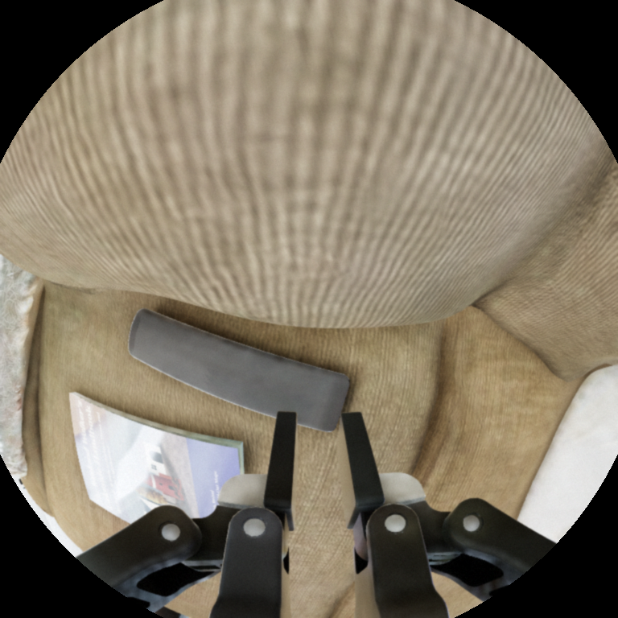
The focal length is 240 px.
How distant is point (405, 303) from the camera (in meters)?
0.087

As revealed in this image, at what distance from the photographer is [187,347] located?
0.156m

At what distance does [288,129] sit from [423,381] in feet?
0.642

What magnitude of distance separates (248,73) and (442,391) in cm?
22.8

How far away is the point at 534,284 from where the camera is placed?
109mm

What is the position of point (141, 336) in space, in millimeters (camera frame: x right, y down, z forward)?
(-136, 22, 156)

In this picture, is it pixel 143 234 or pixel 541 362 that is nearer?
pixel 143 234

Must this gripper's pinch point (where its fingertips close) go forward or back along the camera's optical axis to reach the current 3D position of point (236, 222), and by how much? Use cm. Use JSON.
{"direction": "back", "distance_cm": 3.5}

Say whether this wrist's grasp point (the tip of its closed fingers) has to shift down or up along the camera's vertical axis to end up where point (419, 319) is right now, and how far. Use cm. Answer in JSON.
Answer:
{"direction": "up", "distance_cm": 4.1}

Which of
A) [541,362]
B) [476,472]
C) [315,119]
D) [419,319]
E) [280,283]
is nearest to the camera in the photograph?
[315,119]

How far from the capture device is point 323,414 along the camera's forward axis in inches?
5.95

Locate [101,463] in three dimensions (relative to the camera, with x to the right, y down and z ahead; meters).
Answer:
(-0.229, 0.170, 0.146)

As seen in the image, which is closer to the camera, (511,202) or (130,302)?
(511,202)

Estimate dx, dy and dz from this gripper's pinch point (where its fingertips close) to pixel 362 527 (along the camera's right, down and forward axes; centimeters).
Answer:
(0.9, 0.6, -4.2)

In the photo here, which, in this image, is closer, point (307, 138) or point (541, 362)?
point (307, 138)

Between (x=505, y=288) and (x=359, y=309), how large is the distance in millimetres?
138

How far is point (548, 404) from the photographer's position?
0.465 ft

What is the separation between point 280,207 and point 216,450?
18.0 centimetres

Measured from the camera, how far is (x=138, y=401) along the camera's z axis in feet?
0.556

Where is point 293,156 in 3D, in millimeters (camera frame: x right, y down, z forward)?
(-3, -25, 33)

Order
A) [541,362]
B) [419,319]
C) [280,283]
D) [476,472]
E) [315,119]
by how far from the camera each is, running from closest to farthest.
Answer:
[315,119] < [280,283] < [419,319] < [476,472] < [541,362]

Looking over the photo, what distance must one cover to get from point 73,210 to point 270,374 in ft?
0.469

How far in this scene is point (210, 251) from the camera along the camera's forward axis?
0.166 ft

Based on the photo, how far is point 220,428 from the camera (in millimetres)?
167

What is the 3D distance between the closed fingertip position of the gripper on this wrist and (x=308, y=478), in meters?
0.116

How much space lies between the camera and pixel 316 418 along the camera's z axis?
15.1cm

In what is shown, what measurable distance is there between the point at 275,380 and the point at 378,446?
9.9cm
